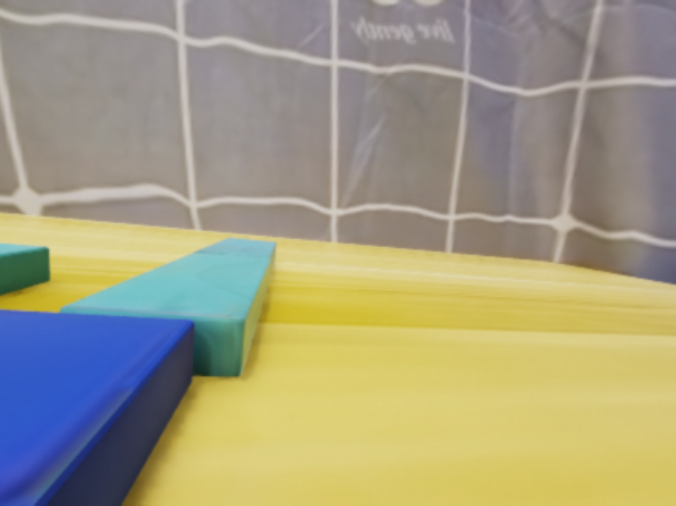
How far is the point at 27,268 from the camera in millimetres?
58

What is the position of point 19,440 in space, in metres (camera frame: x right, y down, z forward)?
(-0.025, 0.014, 0.015)

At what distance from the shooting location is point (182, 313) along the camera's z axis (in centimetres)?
3.9

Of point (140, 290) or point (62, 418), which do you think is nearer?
point (62, 418)

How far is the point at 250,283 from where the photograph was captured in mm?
61

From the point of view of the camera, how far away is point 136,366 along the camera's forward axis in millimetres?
25

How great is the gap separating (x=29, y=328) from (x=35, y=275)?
64mm

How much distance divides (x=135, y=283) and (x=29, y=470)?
4.4 centimetres

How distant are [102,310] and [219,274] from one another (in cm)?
3.0

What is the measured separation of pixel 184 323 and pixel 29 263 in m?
0.073

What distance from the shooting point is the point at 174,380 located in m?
0.031

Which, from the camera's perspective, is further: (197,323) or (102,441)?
(197,323)

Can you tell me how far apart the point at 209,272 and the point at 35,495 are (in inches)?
2.27

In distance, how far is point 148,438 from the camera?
25mm

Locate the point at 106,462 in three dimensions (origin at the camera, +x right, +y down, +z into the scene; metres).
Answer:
(-0.022, 0.018, 0.018)

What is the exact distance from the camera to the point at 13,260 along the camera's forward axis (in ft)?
0.177

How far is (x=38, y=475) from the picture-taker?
13mm

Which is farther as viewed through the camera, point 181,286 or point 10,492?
point 181,286

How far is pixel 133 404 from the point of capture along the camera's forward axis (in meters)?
0.021

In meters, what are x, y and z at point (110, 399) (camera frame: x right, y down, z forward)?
(-0.023, 0.013, 0.020)
